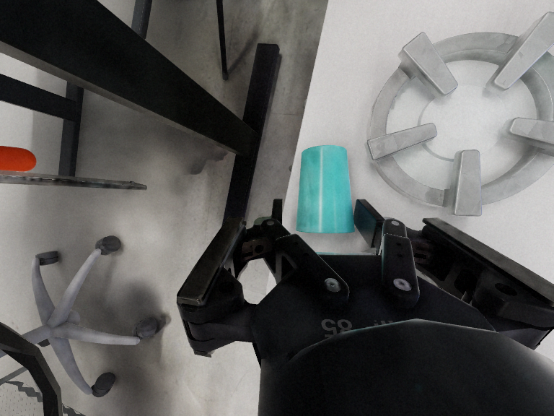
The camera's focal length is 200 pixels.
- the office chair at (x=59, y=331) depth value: 28.8 in.
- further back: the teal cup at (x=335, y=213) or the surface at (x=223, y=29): The surface at (x=223, y=29).
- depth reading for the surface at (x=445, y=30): 6.4 in.
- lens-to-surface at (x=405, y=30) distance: 6.7 in.
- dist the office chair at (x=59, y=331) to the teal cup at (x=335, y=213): 43.7 in.
